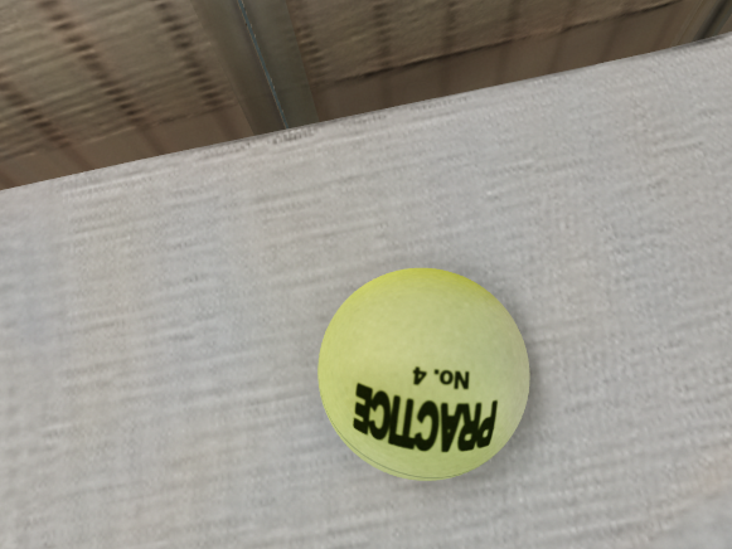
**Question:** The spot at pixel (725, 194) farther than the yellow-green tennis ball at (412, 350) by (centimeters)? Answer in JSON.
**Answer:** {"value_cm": 7.6}

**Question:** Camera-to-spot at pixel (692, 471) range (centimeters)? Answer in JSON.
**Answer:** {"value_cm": 22.0}

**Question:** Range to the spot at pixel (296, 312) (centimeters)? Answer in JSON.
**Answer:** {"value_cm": 24.8}

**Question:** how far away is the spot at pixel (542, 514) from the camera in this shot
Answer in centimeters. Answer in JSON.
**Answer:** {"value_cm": 22.0}

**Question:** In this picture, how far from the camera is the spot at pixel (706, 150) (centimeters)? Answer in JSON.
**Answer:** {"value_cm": 25.5}

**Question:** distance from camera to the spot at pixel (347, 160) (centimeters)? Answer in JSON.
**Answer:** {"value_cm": 26.7}

